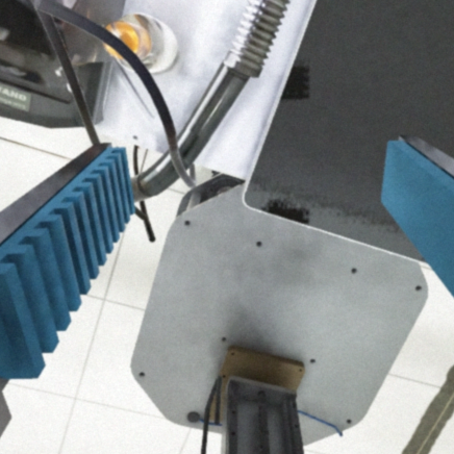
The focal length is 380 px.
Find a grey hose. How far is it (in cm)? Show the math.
Position in the image: (227, 83)
Opposite edges: (193, 108), (219, 124)
Size in the image = sqrt((219 - 193)^2 + (124 - 108)^2) = 31 px
Real size ≈ 1.8 cm
Distance from the camera = focal length * real size / size in the image = 380 * 1.8 / 31 = 22.1 cm
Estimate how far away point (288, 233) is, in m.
0.713
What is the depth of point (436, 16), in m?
0.223
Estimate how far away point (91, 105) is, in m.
0.222
